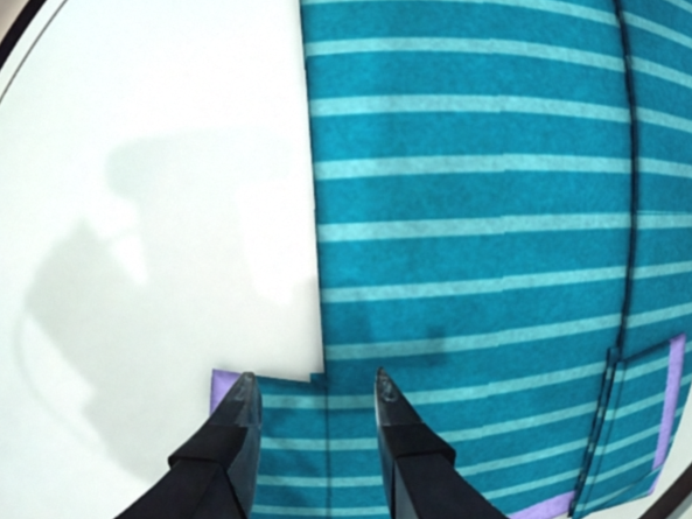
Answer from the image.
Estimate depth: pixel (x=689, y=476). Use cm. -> ~33.3 cm.
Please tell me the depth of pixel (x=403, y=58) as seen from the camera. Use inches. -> ~5.5 in.
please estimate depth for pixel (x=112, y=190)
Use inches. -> ~5.9 in.
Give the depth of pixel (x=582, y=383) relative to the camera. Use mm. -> ~171 mm.
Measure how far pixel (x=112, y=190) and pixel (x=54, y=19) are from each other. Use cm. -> ~10.7 cm.
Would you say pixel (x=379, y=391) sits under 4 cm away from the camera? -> No.
